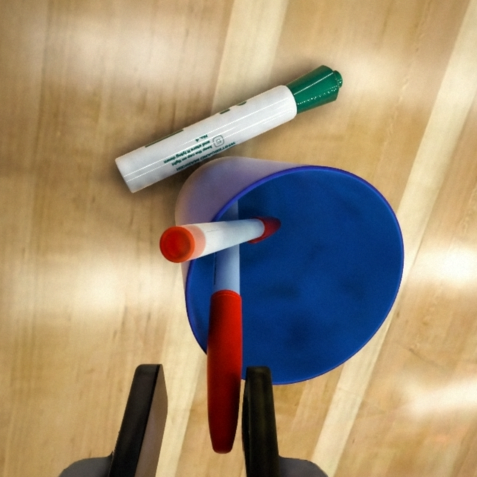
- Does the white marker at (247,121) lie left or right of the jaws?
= right
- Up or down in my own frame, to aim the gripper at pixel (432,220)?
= down
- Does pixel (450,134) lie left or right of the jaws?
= right
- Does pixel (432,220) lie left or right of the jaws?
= right
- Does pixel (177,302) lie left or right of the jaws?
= left
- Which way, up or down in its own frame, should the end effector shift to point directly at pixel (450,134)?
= up
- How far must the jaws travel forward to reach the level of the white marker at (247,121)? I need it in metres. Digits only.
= 0.113
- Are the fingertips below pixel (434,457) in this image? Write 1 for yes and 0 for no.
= 0
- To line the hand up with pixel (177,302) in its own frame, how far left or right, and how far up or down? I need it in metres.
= left 0.025; down 0.053
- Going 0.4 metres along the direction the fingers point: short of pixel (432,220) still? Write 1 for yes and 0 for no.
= 0
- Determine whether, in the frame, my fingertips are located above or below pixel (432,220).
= below
